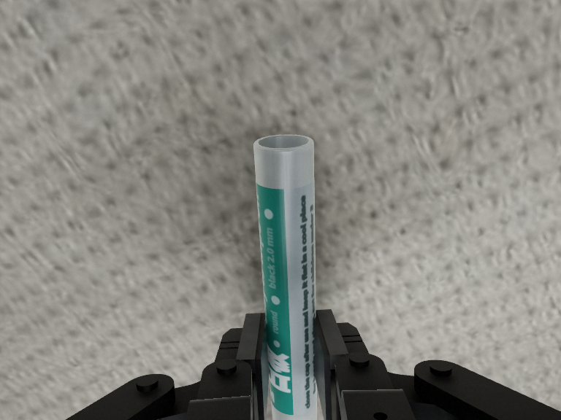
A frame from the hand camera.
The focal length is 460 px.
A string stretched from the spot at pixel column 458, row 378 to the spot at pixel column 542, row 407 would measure 0.017 m.
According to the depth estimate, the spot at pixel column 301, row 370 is 0.148 m from the camera.
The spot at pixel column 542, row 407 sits 0.091 m from the camera.
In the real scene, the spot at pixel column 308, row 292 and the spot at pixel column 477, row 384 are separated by 0.053 m, point to point.
